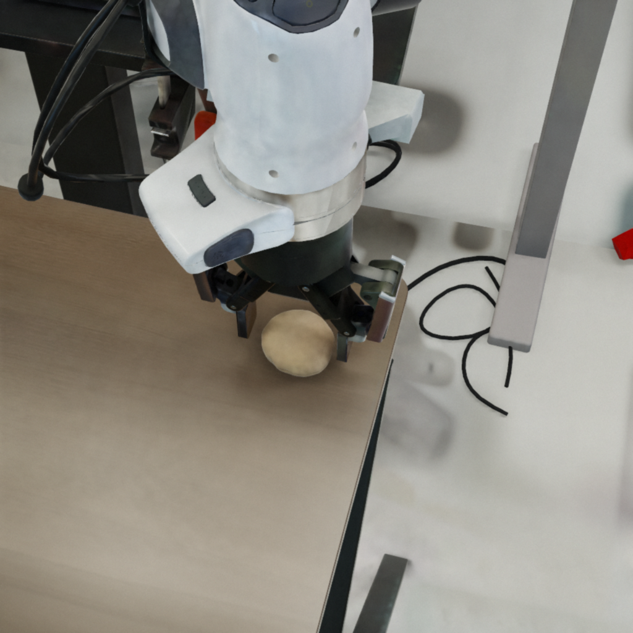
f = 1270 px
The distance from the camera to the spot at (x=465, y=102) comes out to 198.9 centimetres.
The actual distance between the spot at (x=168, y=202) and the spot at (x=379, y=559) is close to 95.0 centimetres.
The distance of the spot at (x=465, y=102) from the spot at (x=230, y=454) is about 123.0 centimetres.
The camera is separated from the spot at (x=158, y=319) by 93.5 centimetres.
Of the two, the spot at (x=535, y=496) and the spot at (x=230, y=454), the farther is the spot at (x=535, y=496).
